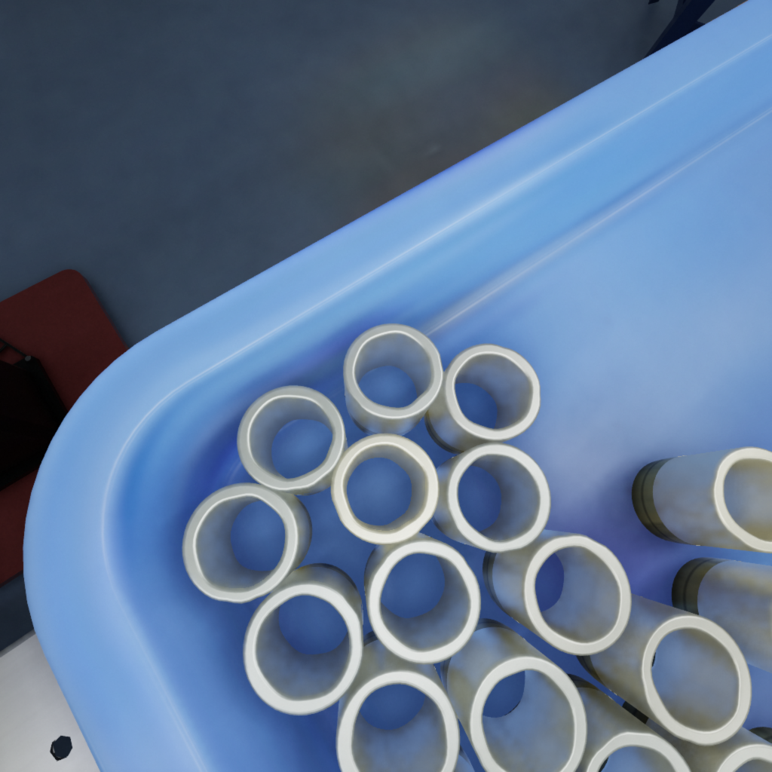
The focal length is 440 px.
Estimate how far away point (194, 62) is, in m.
1.067
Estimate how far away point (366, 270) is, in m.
0.103
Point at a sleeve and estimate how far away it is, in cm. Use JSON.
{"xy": [524, 504], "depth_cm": 10.2}
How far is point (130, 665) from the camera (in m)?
0.079
